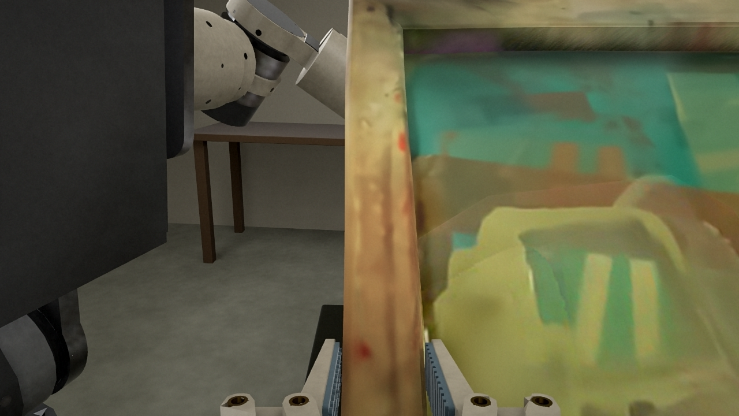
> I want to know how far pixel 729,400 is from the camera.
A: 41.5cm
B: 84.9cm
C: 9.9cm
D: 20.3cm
D
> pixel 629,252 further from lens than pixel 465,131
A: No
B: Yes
A
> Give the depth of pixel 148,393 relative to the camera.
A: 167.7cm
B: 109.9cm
A
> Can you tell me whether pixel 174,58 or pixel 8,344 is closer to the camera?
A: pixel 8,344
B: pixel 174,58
A
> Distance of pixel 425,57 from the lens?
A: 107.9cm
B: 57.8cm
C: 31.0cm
C
